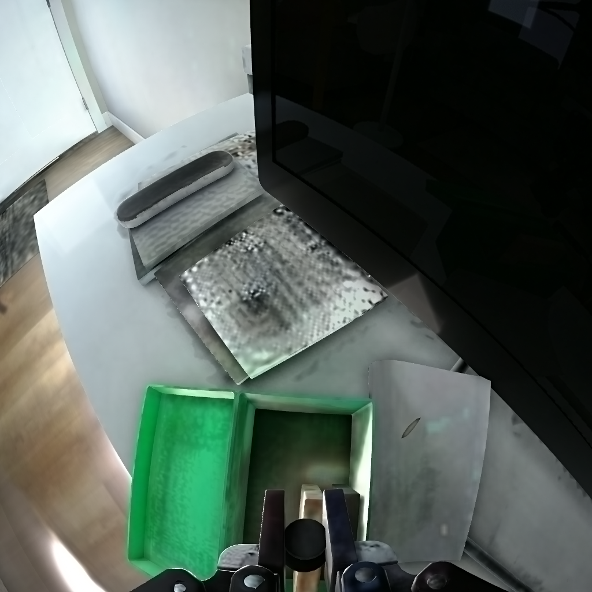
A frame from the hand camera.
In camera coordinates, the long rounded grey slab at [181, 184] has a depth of 27.8 cm.
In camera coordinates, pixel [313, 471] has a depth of 19.6 cm.
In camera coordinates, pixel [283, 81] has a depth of 16.6 cm.
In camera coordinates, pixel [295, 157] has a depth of 21.2 cm.
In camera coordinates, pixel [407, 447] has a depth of 19.1 cm.
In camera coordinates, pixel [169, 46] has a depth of 57.6 cm.
